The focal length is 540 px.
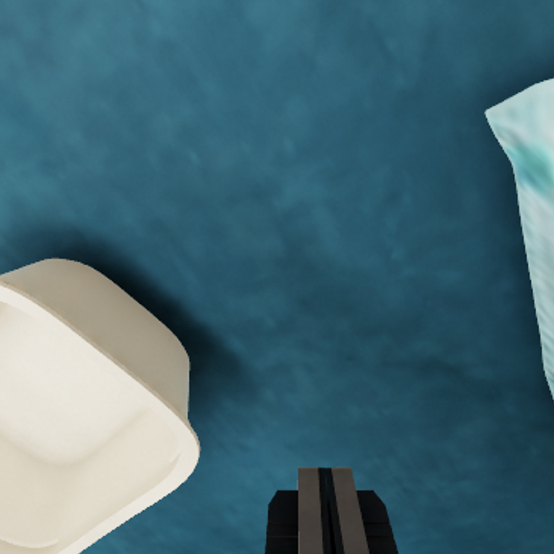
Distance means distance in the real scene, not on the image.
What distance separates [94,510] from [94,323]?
0.116 metres

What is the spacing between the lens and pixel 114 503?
27.6 centimetres

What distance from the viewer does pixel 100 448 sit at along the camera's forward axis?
321mm

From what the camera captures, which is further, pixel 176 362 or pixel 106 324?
pixel 176 362

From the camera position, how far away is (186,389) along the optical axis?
249 mm

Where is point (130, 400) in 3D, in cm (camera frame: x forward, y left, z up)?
(30.0, 7.7, -6.3)

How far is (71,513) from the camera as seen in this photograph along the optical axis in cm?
30.9

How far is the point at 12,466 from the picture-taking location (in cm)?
33.5

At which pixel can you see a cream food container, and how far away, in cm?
[34, 364], 30.0 cm

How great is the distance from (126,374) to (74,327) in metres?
0.026

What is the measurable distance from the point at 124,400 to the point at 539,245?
222 millimetres

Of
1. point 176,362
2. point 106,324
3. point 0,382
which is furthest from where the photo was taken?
point 0,382

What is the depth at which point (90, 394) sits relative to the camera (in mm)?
304

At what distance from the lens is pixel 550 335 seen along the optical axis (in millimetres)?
198

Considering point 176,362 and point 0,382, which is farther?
point 0,382

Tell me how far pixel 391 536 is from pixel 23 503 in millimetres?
273

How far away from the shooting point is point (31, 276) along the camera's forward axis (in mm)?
223

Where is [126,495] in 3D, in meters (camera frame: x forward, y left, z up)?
(0.269, 0.070, -0.099)
